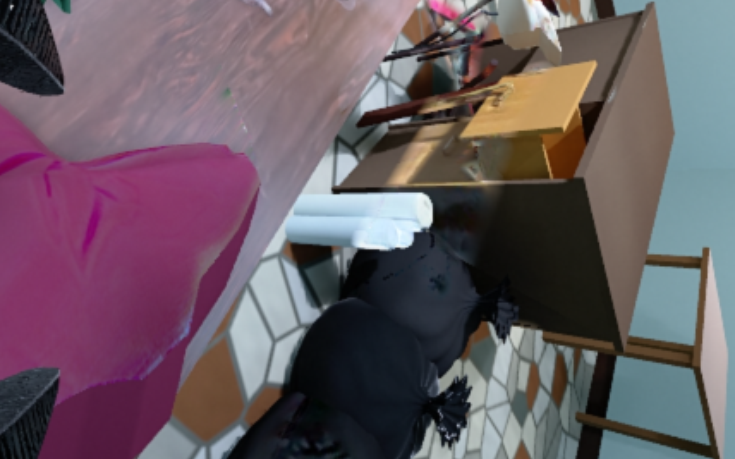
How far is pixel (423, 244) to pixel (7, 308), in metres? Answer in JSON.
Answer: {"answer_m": 1.407}
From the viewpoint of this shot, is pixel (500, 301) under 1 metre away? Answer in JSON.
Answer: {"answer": false}
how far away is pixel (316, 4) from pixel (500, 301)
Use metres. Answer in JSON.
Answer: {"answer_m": 1.254}
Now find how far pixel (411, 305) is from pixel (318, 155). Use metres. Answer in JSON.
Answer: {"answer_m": 0.987}
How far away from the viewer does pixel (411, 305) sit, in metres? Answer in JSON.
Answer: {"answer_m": 1.568}
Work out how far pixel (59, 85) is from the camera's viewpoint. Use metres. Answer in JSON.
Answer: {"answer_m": 0.150}
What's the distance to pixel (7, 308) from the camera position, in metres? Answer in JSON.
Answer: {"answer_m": 0.297}
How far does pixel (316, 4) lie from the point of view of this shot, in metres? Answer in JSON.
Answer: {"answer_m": 0.632}
